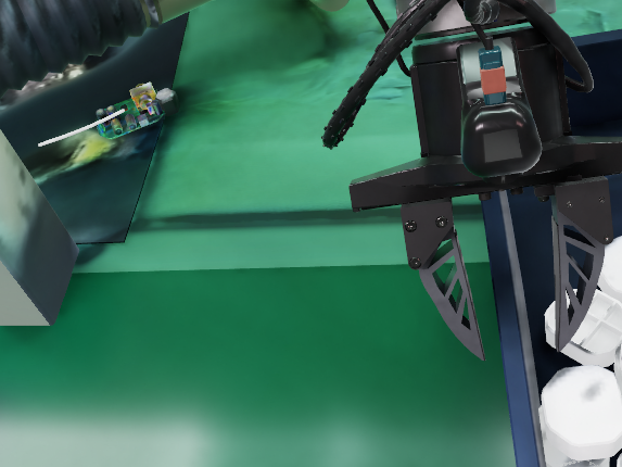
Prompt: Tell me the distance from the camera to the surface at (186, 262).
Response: approximately 691 mm

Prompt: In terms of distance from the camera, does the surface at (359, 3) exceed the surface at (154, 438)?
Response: yes

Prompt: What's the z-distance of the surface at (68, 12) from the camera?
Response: approximately 702 mm

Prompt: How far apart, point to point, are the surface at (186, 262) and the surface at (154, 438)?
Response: approximately 136 mm

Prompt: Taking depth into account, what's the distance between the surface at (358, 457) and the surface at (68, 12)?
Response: approximately 374 mm

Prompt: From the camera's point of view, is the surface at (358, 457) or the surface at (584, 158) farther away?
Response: the surface at (358, 457)

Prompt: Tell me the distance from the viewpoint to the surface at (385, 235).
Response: approximately 667 mm

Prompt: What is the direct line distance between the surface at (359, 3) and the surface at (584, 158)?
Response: approximately 402 mm

